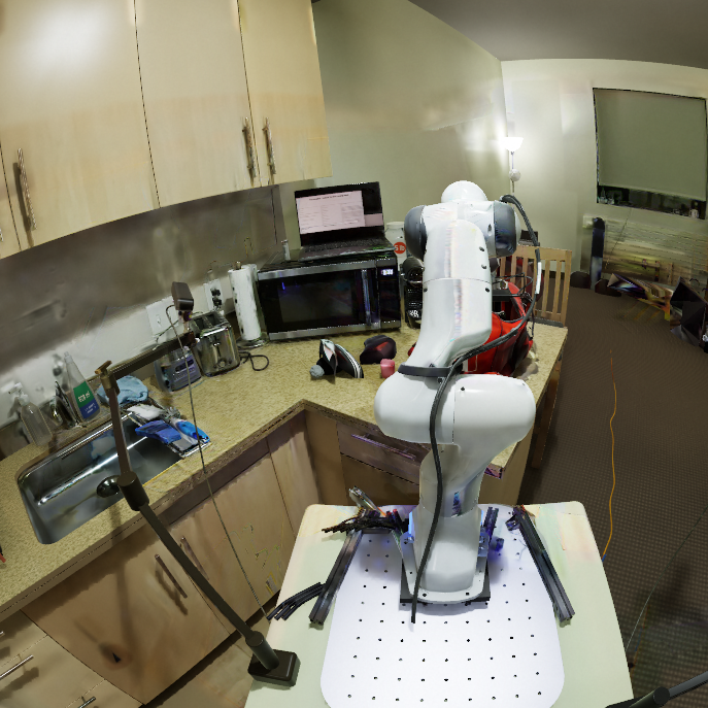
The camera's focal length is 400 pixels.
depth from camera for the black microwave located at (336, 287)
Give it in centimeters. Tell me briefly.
Approximately 143.3 centimeters.

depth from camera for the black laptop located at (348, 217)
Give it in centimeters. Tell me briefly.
Approximately 160.9 centimeters.

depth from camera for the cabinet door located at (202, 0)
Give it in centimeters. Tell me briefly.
Approximately 85.9 centimeters.

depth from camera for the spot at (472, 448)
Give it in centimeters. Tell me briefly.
Approximately 57.5 centimeters.

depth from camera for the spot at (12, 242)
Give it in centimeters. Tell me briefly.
Approximately 68.2 centimeters.

